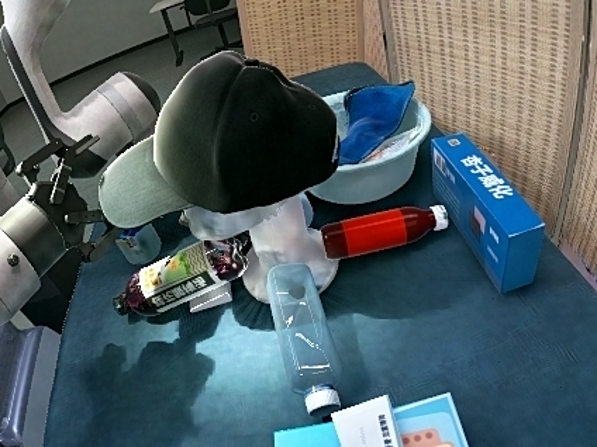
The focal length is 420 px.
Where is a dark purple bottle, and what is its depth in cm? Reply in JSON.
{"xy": [161, 283], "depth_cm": 50.4}
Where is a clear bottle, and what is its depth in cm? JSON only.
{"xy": [303, 302], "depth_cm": 44.3}
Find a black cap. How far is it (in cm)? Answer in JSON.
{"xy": [237, 107], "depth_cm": 35.7}
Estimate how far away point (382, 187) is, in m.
0.614
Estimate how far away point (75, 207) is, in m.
0.406
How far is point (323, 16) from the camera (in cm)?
144.7
